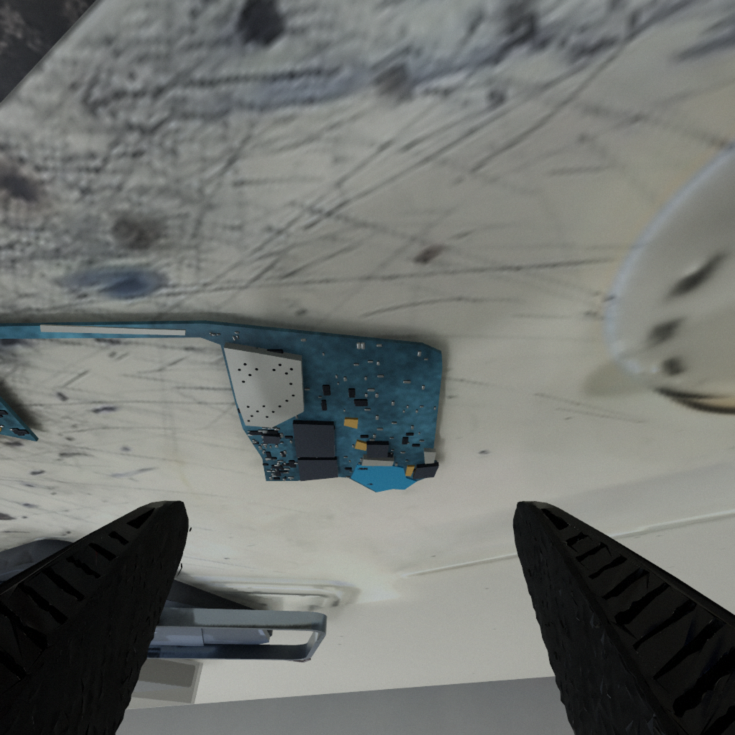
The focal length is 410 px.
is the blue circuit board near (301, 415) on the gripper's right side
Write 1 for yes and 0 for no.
0
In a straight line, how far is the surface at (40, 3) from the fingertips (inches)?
6.0 inches in a straight line.
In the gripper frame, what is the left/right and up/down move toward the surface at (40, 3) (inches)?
Move 3.4 inches left and 3.7 inches up.
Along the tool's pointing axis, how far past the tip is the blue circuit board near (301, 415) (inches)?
About 0.7 inches, forward only.
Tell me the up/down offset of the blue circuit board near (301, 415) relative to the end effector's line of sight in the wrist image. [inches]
0.2 inches up relative to the gripper axis.
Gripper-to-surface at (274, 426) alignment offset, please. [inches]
I'd say 0.8 inches left and 0.1 inches up.
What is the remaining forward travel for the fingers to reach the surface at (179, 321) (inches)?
Around 0.4 inches to go.
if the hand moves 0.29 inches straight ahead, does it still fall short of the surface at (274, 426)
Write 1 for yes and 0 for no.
1
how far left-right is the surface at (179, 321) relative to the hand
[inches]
1.3 inches left, approximately.
